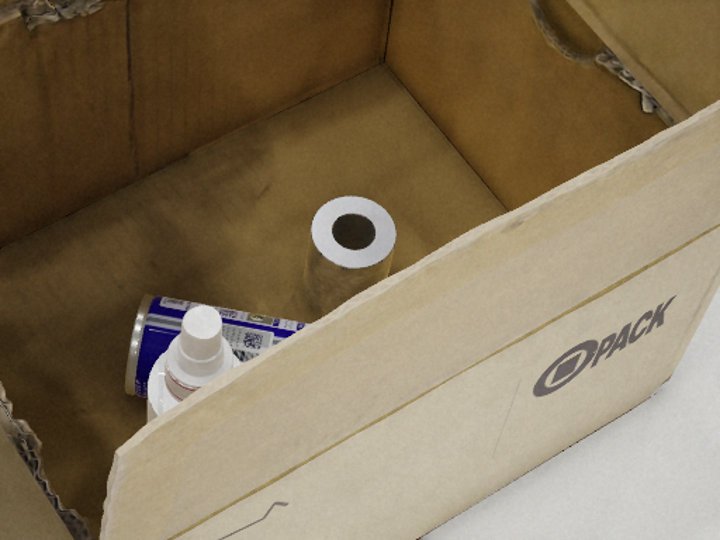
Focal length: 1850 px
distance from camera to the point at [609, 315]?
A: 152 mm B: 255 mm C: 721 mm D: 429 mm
C: 721 mm
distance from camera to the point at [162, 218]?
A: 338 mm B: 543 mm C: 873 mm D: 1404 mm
C: 873 mm
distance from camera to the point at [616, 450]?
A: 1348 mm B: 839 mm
B: 839 mm
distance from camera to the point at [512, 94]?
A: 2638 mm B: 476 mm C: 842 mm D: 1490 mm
C: 842 mm
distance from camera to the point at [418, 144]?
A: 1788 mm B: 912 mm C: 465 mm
B: 912 mm
